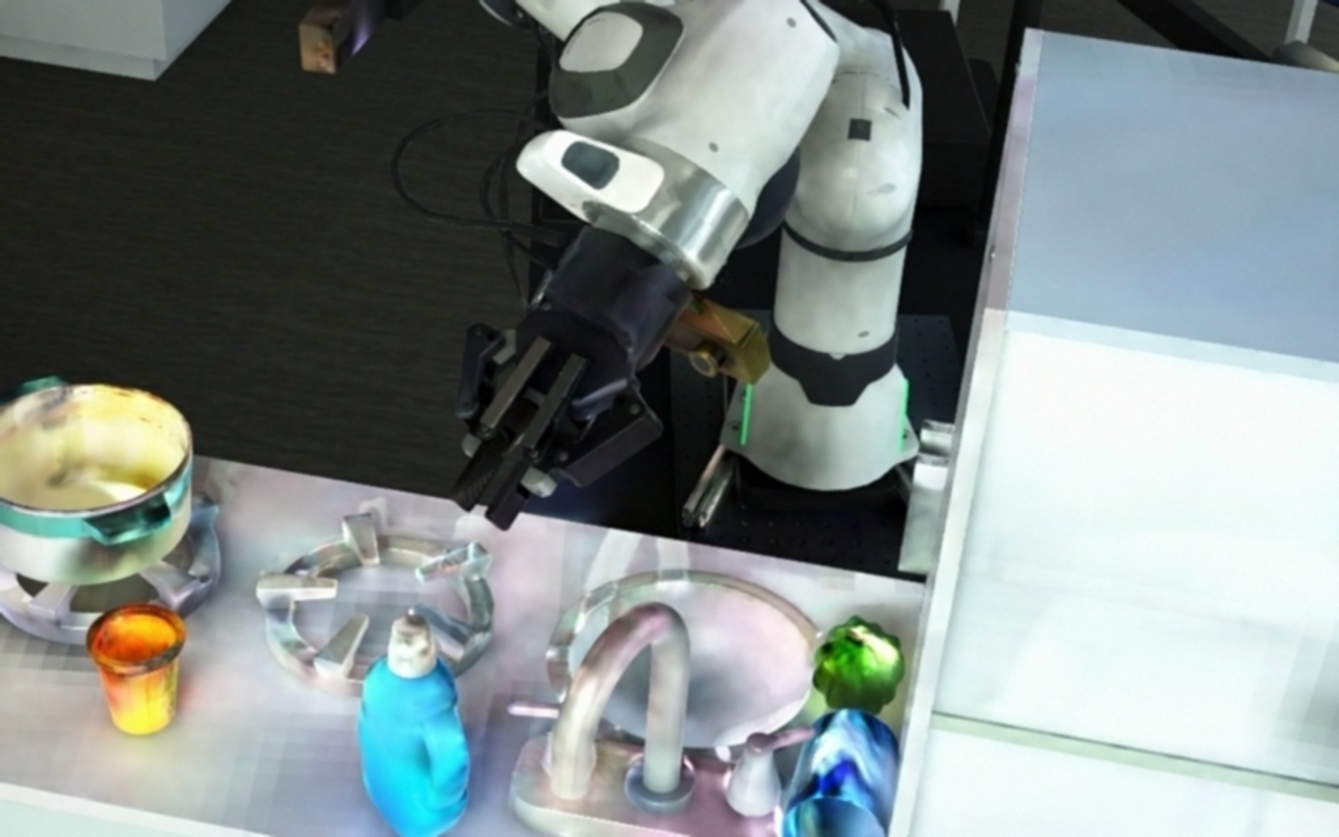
Please, the length of the yellow-orange cup seen at <139, 695>?
a) 1.8 inches
b) 2.7 inches
Answer: b
Could you tell me whether the yellow-orange cup seen at <139, 695> would fit into a gap 3 inches wide?
a) No
b) Yes
Answer: b
What's the depth of the cream pot in this frame?
a) 158.8 inches
b) 89.7 inches
c) 50.7 inches
Answer: c
What's the depth of the blue dish soap bottle seen at <424, 738> in this frame?
a) 198.3 inches
b) 41.8 inches
c) 19.2 inches
d) 91.1 inches
Answer: b
